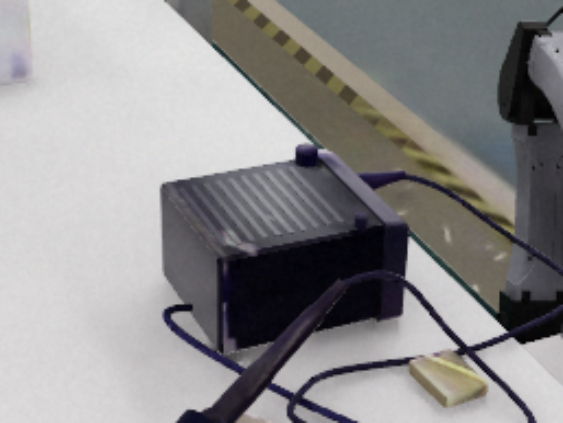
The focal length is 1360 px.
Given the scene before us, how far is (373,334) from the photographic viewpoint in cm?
90.8

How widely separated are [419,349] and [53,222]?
0.984 ft

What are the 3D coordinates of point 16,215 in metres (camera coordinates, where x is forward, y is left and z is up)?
(1.024, 0.198, -0.004)

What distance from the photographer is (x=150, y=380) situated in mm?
855

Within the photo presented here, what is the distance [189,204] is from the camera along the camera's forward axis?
2.924ft

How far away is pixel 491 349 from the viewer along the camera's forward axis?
90.1 centimetres

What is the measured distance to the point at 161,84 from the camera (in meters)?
1.236

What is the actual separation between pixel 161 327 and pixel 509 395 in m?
0.235

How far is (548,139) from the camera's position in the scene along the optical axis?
1474 millimetres

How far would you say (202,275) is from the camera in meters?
0.870

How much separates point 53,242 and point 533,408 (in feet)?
1.214

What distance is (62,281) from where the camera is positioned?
0.949 metres

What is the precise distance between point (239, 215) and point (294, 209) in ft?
0.122

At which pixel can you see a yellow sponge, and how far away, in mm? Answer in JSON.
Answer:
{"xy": [443, 380], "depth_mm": 848}

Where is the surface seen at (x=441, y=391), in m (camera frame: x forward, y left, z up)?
(0.839, -0.099, -0.111)
